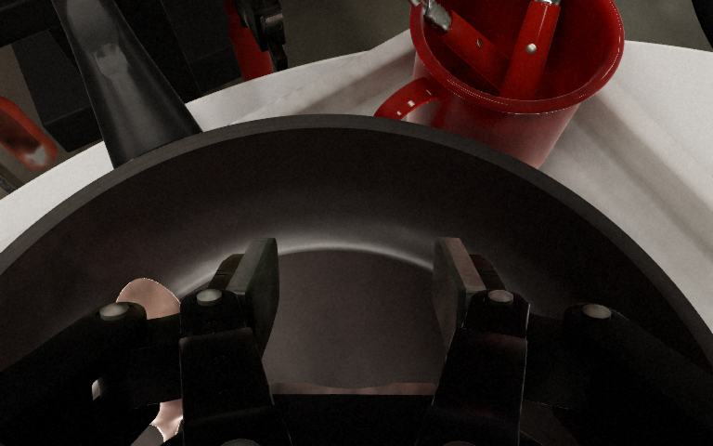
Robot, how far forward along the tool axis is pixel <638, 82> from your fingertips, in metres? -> 0.181 m.
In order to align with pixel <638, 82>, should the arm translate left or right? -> Right.
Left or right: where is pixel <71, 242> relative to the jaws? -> Left.
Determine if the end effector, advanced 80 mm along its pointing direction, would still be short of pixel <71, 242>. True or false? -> False.
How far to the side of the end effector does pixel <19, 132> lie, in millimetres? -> 261 mm to the left.
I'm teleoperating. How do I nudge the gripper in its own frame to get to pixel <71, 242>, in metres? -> 0.119 m to the left / 0.017 m down / 0.063 m forward.
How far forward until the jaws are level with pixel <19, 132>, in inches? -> 10.7 in.
